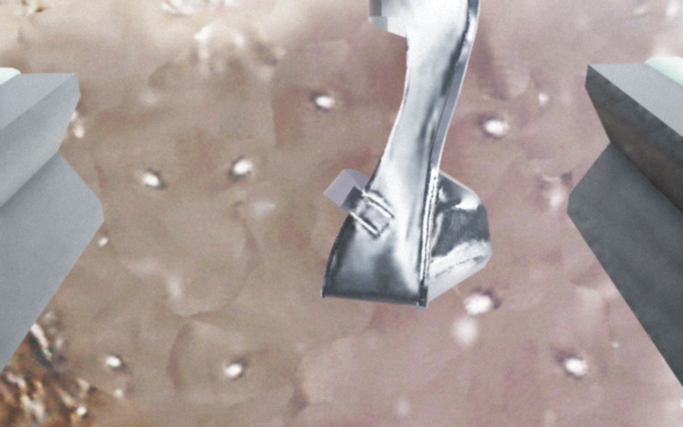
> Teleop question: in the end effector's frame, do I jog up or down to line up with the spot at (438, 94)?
down
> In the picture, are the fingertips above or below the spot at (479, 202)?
above
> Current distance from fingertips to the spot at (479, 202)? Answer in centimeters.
about 24.0 centimetres
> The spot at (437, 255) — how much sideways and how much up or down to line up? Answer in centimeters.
right: 4.8 centimetres, then down: 13.3 centimetres
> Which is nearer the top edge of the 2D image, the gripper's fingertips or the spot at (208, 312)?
the gripper's fingertips
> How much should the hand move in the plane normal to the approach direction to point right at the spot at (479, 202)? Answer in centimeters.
right: 6.8 centimetres, then down: 10.9 centimetres
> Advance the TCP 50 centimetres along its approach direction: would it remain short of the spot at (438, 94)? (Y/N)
N
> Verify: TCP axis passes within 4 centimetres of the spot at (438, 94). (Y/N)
N
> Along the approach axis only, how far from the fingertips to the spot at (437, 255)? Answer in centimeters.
about 19.4 centimetres
